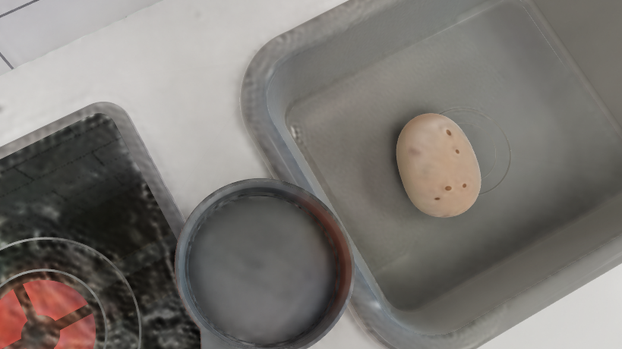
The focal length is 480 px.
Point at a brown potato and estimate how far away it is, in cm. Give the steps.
Location: (453, 186)
Edges: (420, 114), (454, 216)
Size in pixels = sqrt((454 - 420)^2 + (216 - 114)^2) = 108 px
Real size: about 6.2 cm
Depth = focal length * real size / size in pixels = 480 * 6.2 / 108 = 27.6 cm
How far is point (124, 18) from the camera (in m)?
0.25
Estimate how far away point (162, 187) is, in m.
0.23
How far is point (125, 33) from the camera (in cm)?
25.1
